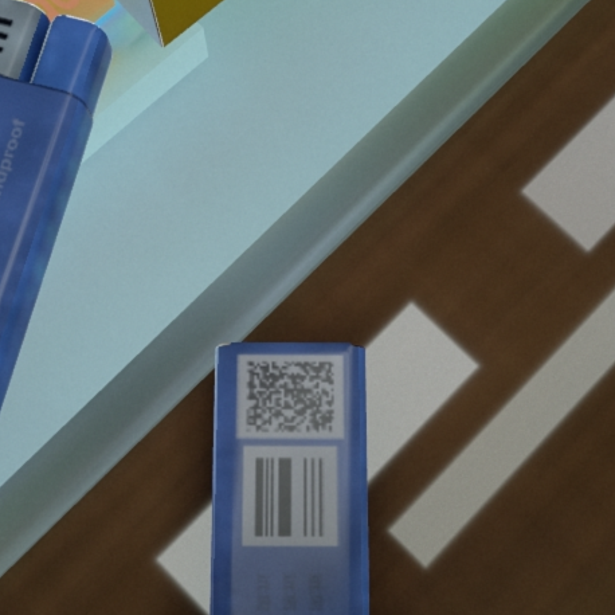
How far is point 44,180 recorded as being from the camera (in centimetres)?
11.8

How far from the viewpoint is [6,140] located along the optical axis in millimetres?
119

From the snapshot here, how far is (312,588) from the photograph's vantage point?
105mm

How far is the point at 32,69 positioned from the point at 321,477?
88 millimetres

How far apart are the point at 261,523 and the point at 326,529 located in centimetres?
1.0

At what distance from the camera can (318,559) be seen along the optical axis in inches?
4.16

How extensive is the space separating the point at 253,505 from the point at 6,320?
5.0cm

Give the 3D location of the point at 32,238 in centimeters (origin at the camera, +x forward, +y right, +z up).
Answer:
(11.7, -4.6, 1.1)

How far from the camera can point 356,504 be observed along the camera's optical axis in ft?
0.355

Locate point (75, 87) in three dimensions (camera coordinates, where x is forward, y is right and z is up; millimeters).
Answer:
(123, -40, 38)

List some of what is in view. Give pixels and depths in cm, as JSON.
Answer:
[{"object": "blue lighter", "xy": [309, 523], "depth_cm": 10.7}]

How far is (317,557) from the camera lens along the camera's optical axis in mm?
106

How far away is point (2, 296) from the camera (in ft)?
0.372

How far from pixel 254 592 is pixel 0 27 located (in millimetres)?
104

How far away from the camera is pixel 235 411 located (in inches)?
4.34
